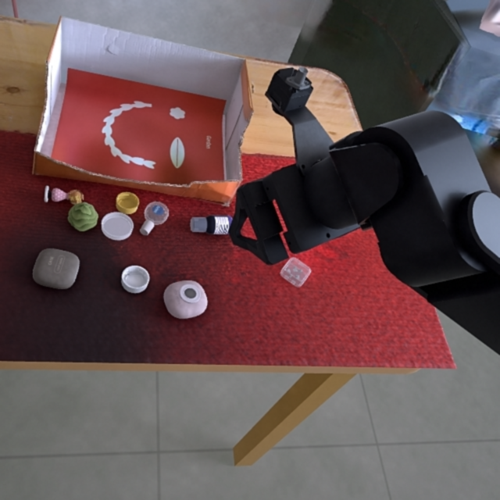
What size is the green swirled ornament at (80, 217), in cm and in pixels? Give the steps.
Real size ≈ 3.6 cm
Edges: (70, 224), (94, 209)
Size in the image = √((94 − 70)² + (224 − 209)²) = 28 px
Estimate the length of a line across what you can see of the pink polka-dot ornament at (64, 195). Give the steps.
Real size ≈ 5.0 cm
Edges: (44, 193), (83, 197)
Size in the image = √((83 − 44)² + (197 − 193)²) = 39 px
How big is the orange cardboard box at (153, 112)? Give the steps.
Real size ≈ 30.1 cm
Edges: (45, 94), (246, 128)
Size in the image = √((246 − 45)² + (128 − 94)²) = 204 px
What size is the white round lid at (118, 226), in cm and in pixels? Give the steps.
Real size ≈ 4.3 cm
Edges: (101, 226), (133, 226)
Size in the image = 133 − 101 = 32 px
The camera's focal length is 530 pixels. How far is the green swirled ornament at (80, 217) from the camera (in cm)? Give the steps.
Depth = focal length × real size ÷ size in the image = 530 × 3.6 ÷ 28 = 68.1 cm
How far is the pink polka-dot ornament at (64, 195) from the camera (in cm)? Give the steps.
Depth = focal length × real size ÷ size in the image = 530 × 5.0 ÷ 39 = 67.9 cm
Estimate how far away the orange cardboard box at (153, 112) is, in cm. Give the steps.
Depth = focal length × real size ÷ size in the image = 530 × 30.1 ÷ 204 = 78.2 cm
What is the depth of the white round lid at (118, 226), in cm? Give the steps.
Depth = focal length × real size ÷ size in the image = 530 × 4.3 ÷ 32 = 71.2 cm
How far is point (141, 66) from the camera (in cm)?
85.4
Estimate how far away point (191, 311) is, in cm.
67.0
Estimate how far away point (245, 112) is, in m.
0.801
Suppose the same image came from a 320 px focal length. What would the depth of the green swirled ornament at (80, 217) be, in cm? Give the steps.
Depth = focal length × real size ÷ size in the image = 320 × 3.6 ÷ 28 = 41.1 cm
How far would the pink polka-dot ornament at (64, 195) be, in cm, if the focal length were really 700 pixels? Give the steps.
Depth = focal length × real size ÷ size in the image = 700 × 5.0 ÷ 39 = 89.7 cm
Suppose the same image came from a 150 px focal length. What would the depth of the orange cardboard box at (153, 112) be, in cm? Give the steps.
Depth = focal length × real size ÷ size in the image = 150 × 30.1 ÷ 204 = 22.1 cm
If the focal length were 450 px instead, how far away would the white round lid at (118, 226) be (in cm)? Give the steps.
Depth = focal length × real size ÷ size in the image = 450 × 4.3 ÷ 32 = 60.5 cm
